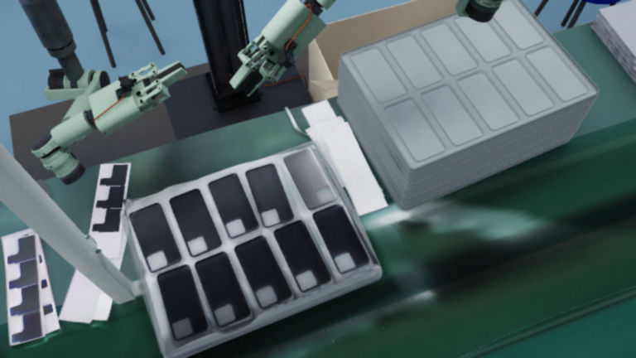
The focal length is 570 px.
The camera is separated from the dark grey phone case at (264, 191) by 1.44 m.
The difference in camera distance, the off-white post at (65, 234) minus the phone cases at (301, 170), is -0.46 m.
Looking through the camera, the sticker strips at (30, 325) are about 1.32 m away.
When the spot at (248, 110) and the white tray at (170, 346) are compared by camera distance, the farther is the spot at (248, 110).
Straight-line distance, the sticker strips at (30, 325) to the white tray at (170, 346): 0.35 m.
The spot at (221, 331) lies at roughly 1.27 m from the camera.
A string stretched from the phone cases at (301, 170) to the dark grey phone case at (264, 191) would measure 0.11 m.
